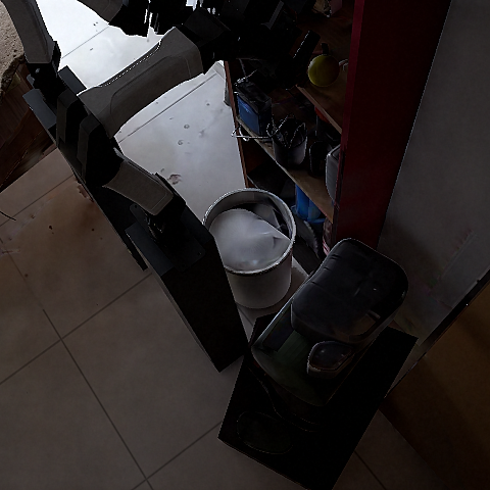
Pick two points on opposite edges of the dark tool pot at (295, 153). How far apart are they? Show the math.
True size: about 10.1 cm
Edges: (272, 145), (307, 135)
Size in the image = sqrt((307 - 272)^2 + (145 - 135)^2) = 36 px
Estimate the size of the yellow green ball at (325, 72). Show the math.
True size: about 6.0 cm
Edges: (313, 59), (334, 81)
Size in the image = sqrt((334 - 313)^2 + (81 - 59)^2) = 30 px
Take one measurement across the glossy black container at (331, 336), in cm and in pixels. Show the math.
True size: about 45.9 cm
Edges: (280, 385), (383, 255)
Size in the image = sqrt((383 - 280)^2 + (385 - 255)^2) = 166 px
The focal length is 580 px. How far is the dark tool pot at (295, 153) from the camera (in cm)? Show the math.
Depth = focal length * true size / size in the image = 580 * 10.1 / 36 = 162.7 cm
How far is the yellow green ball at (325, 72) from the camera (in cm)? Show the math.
Depth = focal length * true size / size in the image = 580 * 6.0 / 30 = 116.0 cm
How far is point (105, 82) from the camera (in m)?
0.83
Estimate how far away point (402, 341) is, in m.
1.77
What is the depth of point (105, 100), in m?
0.82
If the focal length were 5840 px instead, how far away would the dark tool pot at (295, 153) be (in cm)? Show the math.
Depth = focal length * true size / size in the image = 5840 * 10.1 / 36 = 1638.4 cm
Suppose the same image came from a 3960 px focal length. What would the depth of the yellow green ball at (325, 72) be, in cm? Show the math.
Depth = focal length * true size / size in the image = 3960 * 6.0 / 30 = 792.0 cm
